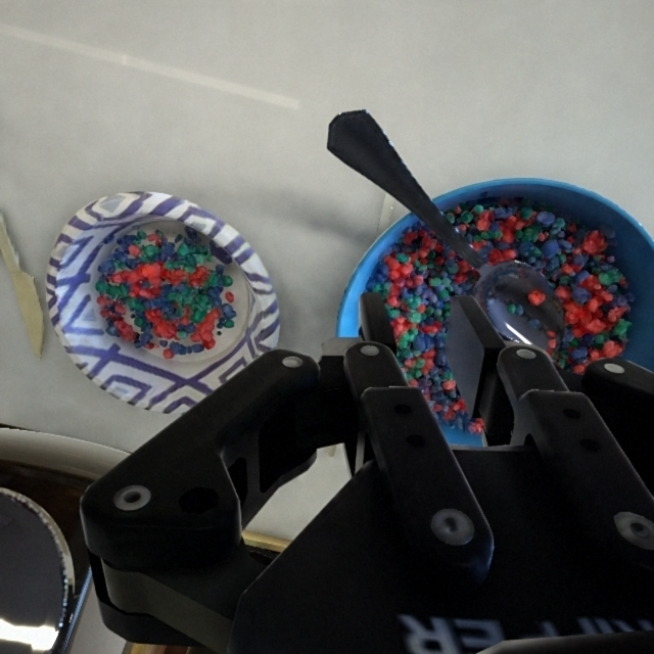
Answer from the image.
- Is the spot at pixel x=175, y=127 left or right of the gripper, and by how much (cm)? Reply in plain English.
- Measured left/right from the fingertips, the spot at pixel x=175, y=127 sits 11.2 cm left.
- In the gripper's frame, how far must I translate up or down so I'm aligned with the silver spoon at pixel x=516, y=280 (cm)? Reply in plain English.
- The up/down offset of the silver spoon at pixel x=516, y=280 from the tool axis, in the tool frame, is 3.7 cm down.
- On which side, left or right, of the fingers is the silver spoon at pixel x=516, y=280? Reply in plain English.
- In the photo, the silver spoon is found to the right of the gripper.
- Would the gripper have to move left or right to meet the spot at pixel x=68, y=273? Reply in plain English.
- The spot at pixel x=68, y=273 lies to the gripper's left.
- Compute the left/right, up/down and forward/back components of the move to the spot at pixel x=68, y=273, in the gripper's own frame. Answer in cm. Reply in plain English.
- In the end effector's own frame, reaching the spot at pixel x=68, y=273 takes a move of 18.4 cm left, 4.2 cm down and 16.2 cm forward.
